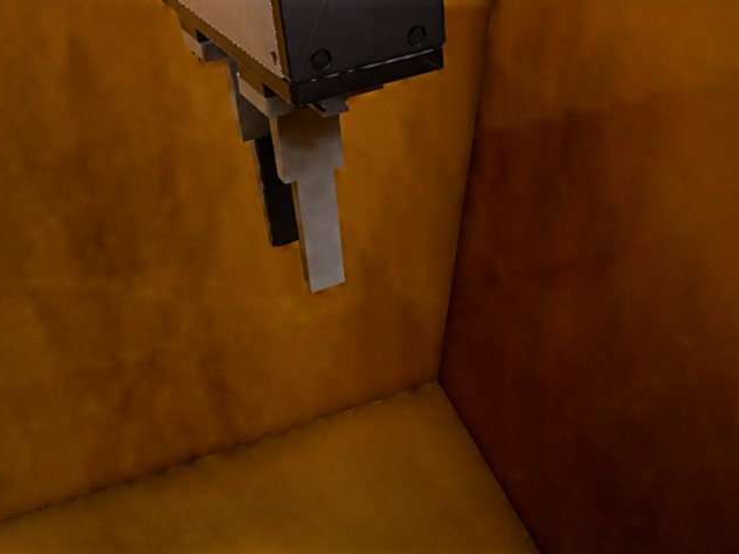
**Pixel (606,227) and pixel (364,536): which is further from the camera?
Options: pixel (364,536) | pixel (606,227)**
pixel (364,536)

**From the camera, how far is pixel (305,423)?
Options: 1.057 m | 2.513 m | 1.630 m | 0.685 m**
0.685 m

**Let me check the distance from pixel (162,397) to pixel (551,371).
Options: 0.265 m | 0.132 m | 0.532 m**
0.265 m

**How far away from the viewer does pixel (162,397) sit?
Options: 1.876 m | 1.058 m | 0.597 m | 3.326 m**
0.597 m

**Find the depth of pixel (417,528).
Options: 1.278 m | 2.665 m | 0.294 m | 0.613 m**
0.613 m

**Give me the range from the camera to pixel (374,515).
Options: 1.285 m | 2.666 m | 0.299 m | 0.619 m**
0.619 m

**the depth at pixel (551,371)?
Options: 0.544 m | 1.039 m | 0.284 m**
0.544 m

